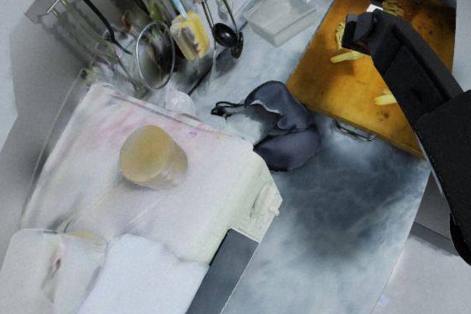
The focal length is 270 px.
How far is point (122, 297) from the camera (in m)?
0.264
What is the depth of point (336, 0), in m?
0.603
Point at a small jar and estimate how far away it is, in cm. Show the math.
Pixel: (145, 159)
Edges: (141, 185), (167, 132)
Size in pixels = √((167 − 141)² + (185 − 132)²) = 59 px
Actual size ≈ 5.7 cm
Depth = focal length × actual size / size in pixels = 270 × 5.7 / 59 = 26.1 cm
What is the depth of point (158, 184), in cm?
26.1
